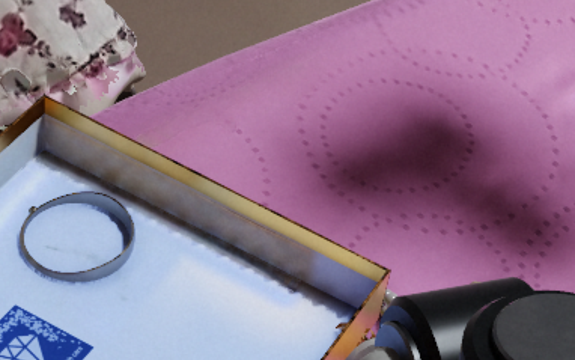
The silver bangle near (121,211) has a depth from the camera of 89.4 cm.
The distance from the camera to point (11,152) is 89.7 cm.
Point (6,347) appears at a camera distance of 82.3 cm.
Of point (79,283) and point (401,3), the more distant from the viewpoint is point (401,3).
